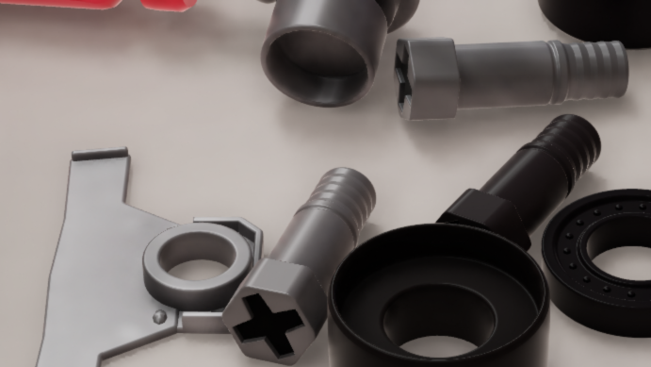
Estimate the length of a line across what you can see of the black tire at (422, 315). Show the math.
Real span ≈ 4.4 cm
Endpoints: (327, 315), (549, 315)
Span in the image = 549 - 327 = 222 px
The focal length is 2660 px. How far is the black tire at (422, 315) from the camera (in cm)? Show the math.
Distance = focal length · real span / span in the image = 2660 · 4.4 / 222 = 52.7 cm
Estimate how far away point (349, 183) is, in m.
0.582
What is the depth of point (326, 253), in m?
0.561
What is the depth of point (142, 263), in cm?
57.0
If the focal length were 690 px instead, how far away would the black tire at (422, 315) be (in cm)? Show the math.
Distance = focal length · real span / span in the image = 690 · 4.4 / 222 = 13.7 cm
